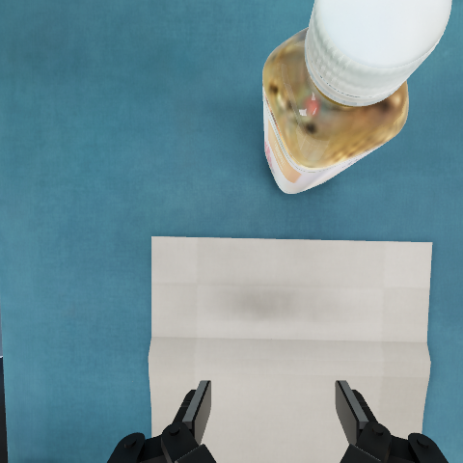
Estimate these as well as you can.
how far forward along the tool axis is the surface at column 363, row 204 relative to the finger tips That'd be 3.1 in.
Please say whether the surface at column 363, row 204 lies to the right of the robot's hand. yep
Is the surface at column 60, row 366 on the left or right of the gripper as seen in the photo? Left.
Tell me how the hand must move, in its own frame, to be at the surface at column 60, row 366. Go 9.1 in left, 1.4 in down and 3.5 in forward.
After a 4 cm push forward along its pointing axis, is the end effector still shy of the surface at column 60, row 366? yep
